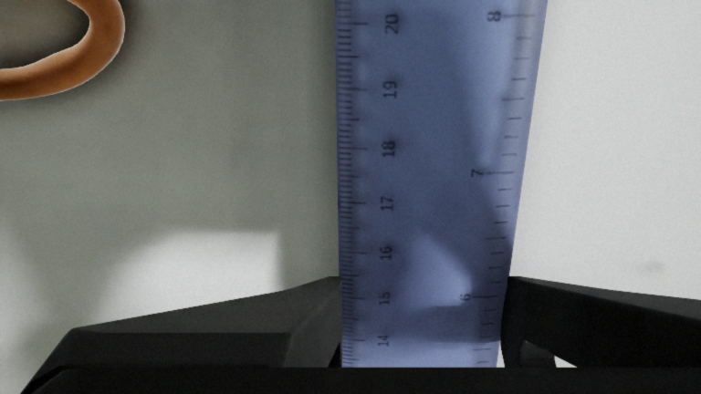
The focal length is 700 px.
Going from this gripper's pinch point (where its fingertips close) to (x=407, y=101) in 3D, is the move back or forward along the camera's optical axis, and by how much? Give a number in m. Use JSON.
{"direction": "back", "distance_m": 0.023}

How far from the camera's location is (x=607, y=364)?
0.270 feet

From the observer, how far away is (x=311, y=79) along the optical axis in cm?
13.7

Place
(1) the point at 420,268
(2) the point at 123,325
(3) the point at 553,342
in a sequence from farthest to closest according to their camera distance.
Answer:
(1) the point at 420,268
(3) the point at 553,342
(2) the point at 123,325

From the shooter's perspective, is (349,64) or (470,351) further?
(470,351)

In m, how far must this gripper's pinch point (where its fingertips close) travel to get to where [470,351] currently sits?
0.01

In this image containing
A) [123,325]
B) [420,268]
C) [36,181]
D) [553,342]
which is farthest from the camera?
[36,181]

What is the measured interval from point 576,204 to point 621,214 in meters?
0.01

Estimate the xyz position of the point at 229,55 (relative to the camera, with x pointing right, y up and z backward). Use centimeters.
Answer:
(-2.3, 2.7, -13.5)

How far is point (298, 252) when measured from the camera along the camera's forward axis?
15.9 centimetres

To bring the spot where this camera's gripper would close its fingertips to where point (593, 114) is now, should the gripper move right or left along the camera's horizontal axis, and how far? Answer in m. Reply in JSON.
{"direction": "right", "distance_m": 0.035}

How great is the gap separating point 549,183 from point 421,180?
4.5 cm

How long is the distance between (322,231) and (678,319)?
9.7 centimetres

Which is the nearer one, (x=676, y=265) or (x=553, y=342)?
(x=553, y=342)

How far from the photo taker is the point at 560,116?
0.461 feet

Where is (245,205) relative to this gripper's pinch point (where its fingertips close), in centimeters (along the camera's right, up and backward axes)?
(-3.6, 1.9, -2.1)

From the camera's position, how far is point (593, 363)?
0.09 m

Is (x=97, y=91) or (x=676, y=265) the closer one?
(x=97, y=91)

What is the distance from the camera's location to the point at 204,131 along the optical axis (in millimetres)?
143

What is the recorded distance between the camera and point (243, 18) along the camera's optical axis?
13.1 centimetres

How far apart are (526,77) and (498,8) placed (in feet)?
0.04

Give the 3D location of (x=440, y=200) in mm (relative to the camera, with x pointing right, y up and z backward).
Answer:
(15, -1, -118)

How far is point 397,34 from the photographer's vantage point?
10.3cm

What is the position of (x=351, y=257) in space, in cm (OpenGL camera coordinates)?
(0.0, -1.1, -12.4)

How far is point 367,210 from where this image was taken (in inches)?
4.67

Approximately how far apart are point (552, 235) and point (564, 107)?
0.102 feet

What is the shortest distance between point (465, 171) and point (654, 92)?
4.9cm
